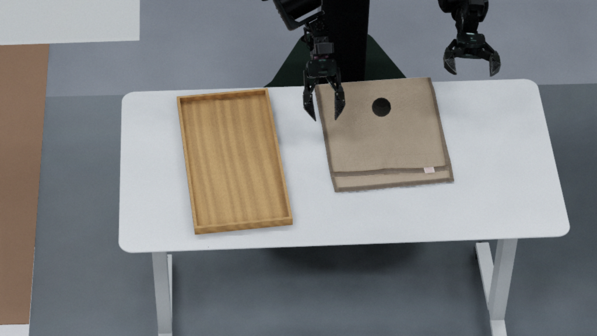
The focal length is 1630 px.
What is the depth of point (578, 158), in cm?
559.8
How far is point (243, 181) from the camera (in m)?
4.418
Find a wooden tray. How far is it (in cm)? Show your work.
Location: (264, 223)
Opposite edges: (194, 230), (289, 220)
Size in pixels = √((289 - 194)² + (230 - 220)²) = 96 px
Physical size ≈ 25.2 cm
Distance = focal length × physical size / size in pixels = 1630 × 25.2 / 96 = 427.9 cm
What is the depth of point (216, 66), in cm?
586.7
